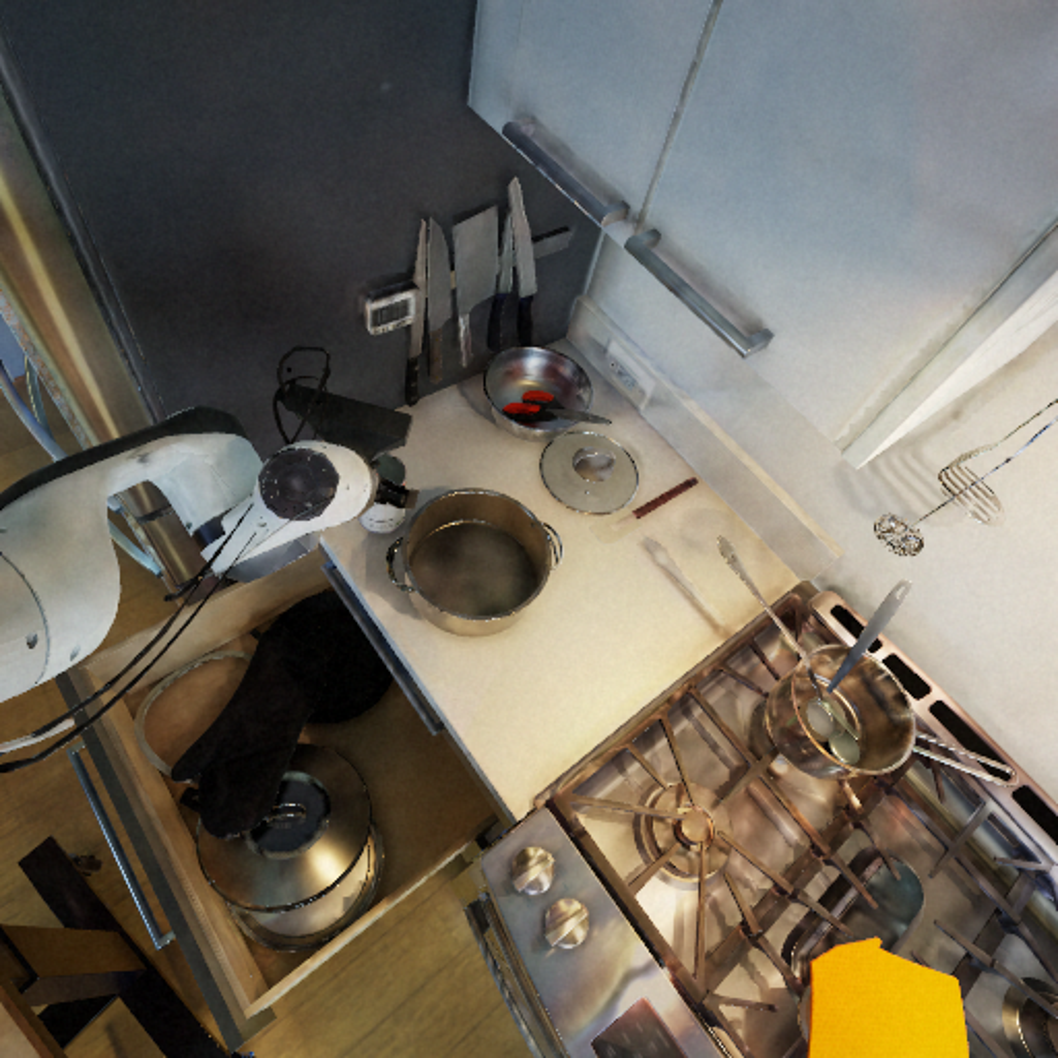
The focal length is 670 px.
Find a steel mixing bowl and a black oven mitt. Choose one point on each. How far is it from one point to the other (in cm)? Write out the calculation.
Steel mixing bowl: at (507, 389), depth ≈ 124.4 cm
Black oven mitt: at (265, 705), depth ≈ 124.1 cm
Difference across the image ≈ 73.7 cm
Depth difference = 124.4 - 124.1 = 0.3 cm
Total distance = sqrt(difference across the image^2 + depth difference^2) = sqrt(73.7^2 + 0.3^2) = 73.7 cm
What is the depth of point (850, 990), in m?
0.697
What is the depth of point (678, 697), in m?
0.963
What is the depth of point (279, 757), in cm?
118.9
